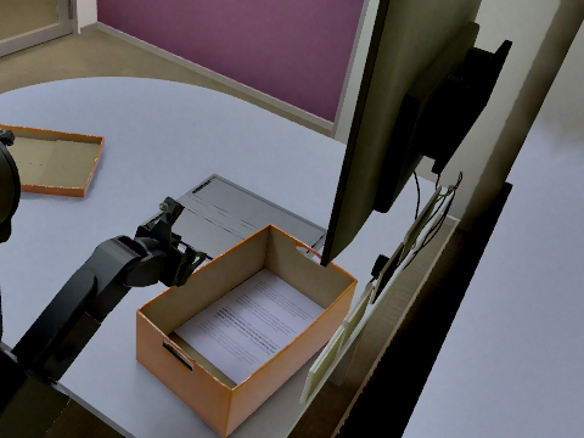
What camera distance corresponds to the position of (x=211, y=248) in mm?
1449

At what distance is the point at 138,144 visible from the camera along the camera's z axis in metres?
1.759

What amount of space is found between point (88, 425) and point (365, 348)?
40.10 inches

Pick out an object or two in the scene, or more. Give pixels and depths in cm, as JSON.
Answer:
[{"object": "orange box", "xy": [205, 285], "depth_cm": 123.0}, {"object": "cable cover", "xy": [253, 209], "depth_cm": 159.9}, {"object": "multi socket plate", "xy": [410, 237], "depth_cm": 125.6}, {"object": "grey cable hatch panel", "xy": [207, 212], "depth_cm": 156.0}]

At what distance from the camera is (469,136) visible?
2.708 metres

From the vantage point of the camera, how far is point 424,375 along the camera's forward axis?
2.191m

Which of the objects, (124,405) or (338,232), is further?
(124,405)

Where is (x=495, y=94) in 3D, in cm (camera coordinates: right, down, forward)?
(88.1, -53.9, 255.6)

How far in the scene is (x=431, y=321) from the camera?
2416 mm

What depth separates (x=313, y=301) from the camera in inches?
53.28

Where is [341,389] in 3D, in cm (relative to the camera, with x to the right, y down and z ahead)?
(17.4, 60.2, 207.5)

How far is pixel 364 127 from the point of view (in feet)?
2.899

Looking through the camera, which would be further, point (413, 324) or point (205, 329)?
point (413, 324)

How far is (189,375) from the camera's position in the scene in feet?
3.417

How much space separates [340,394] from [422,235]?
0.730 metres

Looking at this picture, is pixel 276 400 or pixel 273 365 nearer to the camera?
pixel 273 365

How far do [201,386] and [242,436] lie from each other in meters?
0.133

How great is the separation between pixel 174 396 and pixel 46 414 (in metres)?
0.350
